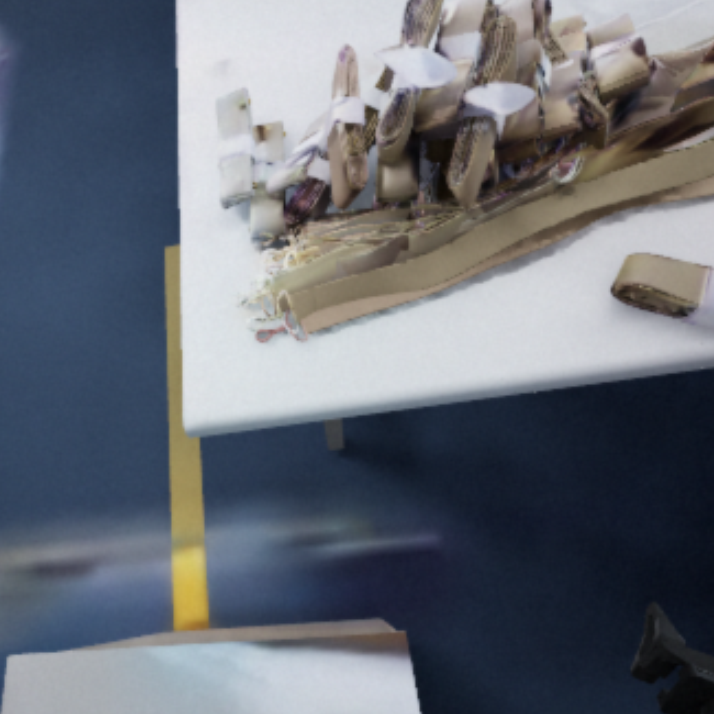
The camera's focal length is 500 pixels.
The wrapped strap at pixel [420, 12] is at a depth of 57 cm.
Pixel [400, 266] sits 61 cm from the camera.
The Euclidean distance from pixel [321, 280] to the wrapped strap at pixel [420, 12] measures 29 cm.
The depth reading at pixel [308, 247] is 61 cm.
